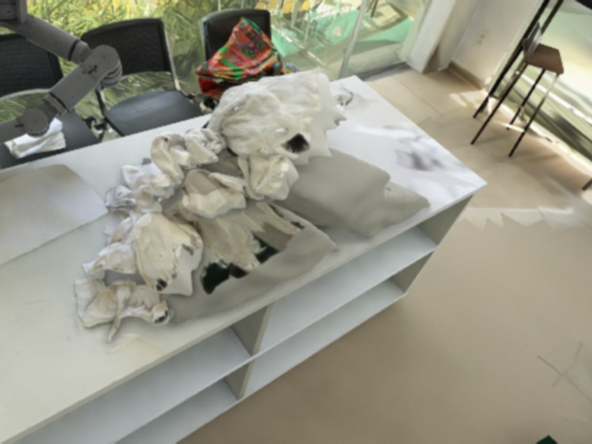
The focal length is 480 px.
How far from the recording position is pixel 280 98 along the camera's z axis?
1169 mm

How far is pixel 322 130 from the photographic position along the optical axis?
116.6cm

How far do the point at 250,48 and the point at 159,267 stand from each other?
1787 millimetres

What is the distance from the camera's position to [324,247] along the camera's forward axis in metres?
1.390

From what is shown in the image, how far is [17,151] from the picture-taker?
80.58 inches

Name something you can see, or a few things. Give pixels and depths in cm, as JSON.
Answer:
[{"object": "flat white sheet", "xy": [57, 206], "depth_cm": 139.8}, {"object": "crumpled white cloth", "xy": [122, 297], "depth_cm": 119.2}]

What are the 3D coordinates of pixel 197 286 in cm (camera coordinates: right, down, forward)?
(-24.5, 16.1, 118.8)

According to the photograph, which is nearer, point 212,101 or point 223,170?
point 223,170

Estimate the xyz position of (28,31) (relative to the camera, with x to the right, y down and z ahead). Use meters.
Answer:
(-0.753, -0.537, 1.330)

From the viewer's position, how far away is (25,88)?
2.204m

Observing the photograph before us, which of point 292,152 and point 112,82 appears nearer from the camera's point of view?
point 292,152

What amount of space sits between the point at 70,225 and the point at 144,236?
14.07 inches

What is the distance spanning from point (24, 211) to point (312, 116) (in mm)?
880

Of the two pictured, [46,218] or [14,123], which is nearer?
[14,123]

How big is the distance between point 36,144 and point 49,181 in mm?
778

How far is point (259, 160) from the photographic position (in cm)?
113.4

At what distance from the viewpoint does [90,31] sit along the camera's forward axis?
2234 mm

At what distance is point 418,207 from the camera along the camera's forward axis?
1.660 m
